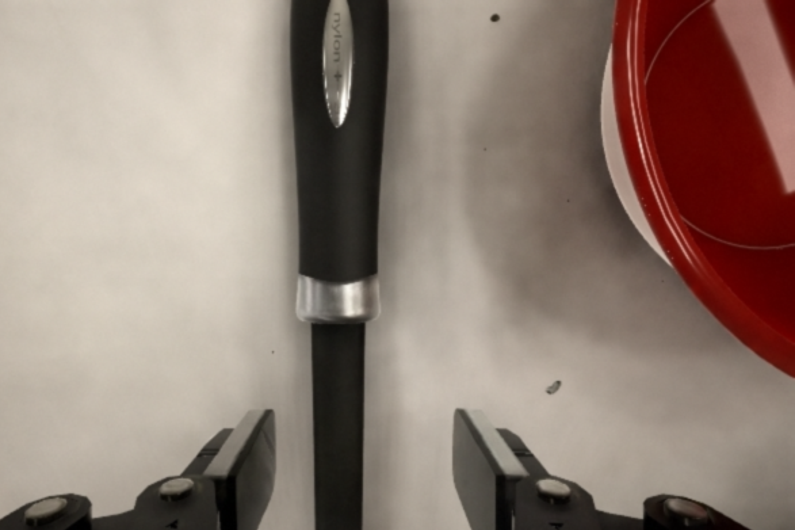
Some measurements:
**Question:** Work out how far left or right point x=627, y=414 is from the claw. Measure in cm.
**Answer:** The TCP must translate sideways to align with point x=627, y=414, by 9.2 centimetres right.

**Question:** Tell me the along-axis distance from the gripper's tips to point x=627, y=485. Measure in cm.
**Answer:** The approach-axis offset between the TCP and point x=627, y=485 is 3.2 centimetres.

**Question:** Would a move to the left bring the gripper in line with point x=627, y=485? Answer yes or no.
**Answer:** no

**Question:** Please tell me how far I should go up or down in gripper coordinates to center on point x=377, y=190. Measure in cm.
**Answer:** The gripper's vertical error to point x=377, y=190, expressed in its own frame, is 6.9 centimetres up.

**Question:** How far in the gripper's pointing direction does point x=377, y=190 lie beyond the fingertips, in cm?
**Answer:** To be level with point x=377, y=190, the gripper must still advance 1.0 centimetres.

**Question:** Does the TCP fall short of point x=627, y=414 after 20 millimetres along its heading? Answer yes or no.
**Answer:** yes

